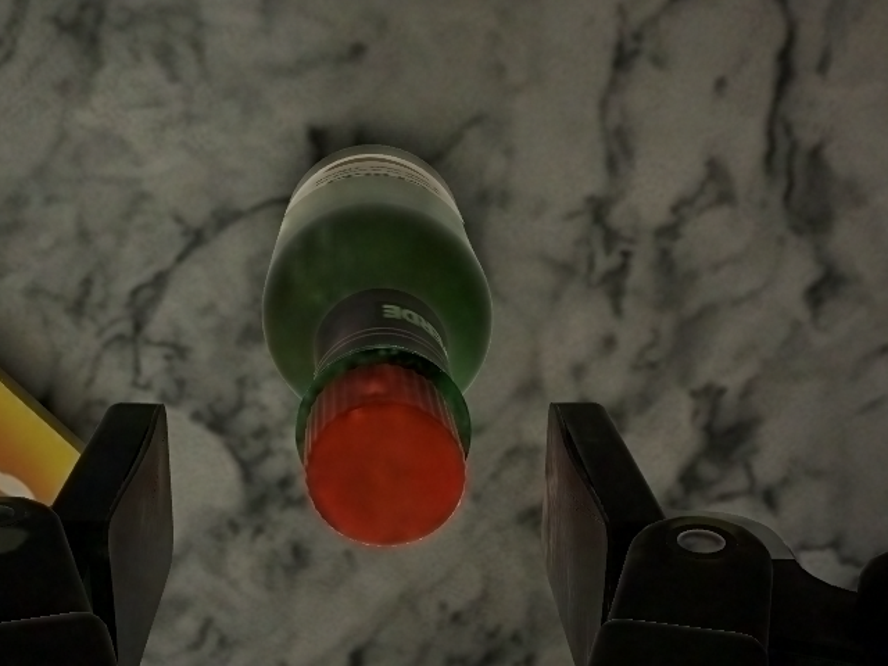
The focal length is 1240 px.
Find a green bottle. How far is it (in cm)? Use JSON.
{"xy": [379, 253], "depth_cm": 23.7}
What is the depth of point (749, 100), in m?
0.335
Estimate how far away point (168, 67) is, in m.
0.334
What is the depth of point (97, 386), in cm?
36.0
